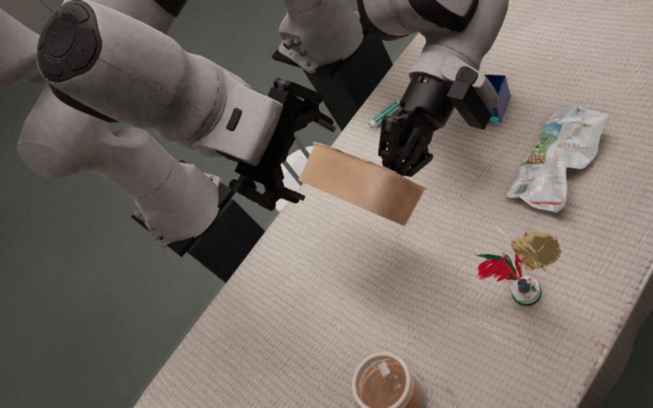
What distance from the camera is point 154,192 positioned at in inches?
42.91

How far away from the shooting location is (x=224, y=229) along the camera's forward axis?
121.6cm

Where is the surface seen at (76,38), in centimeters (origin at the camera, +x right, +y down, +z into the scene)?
(-19.5, -12.9, 45.7)

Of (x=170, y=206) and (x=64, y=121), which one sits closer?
(x=64, y=121)

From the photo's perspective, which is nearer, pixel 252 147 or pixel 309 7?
pixel 252 147

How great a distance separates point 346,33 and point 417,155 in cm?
51.7

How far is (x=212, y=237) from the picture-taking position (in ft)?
3.938

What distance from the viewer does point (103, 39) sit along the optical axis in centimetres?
45.6

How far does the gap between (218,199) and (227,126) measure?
0.678 meters

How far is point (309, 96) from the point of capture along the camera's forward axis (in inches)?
26.28

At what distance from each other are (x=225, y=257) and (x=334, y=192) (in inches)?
21.39

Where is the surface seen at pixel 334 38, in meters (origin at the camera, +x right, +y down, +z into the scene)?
(0.017, -0.355, 1.257)

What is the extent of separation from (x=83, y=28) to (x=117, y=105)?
0.065 metres

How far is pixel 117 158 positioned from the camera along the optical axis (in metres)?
1.002

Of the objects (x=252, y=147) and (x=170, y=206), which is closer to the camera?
(x=252, y=147)

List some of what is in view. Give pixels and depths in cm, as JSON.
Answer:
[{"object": "light brown box", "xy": [359, 178], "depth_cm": 74.3}, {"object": "colourful feather shuttlecock", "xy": [538, 255], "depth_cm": 71.9}]

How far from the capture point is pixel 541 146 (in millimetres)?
918

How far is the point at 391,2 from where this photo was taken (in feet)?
2.690
